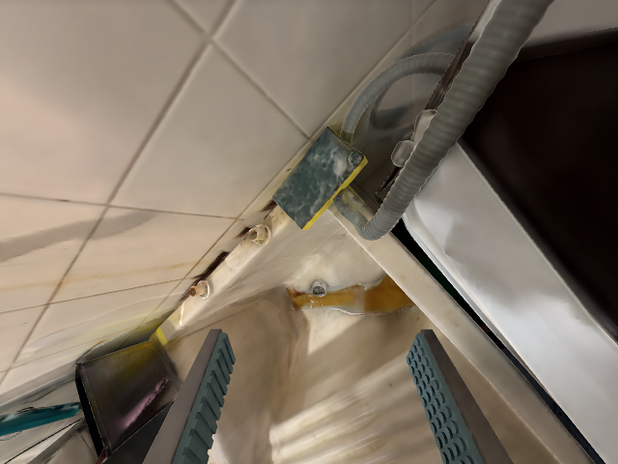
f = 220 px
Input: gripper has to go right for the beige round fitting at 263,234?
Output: Nope.
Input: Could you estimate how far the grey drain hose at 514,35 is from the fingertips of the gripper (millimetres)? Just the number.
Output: 145
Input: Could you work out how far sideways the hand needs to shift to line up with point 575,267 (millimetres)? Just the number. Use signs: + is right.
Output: 124
